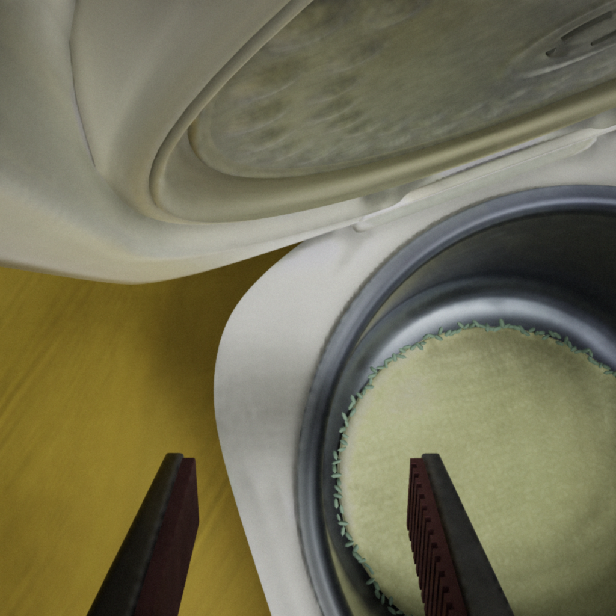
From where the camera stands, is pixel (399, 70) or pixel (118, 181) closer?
Pixel (118, 181)
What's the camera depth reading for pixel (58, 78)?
Approx. 7.4 centimeters
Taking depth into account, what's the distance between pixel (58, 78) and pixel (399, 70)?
Approx. 6.5 centimeters
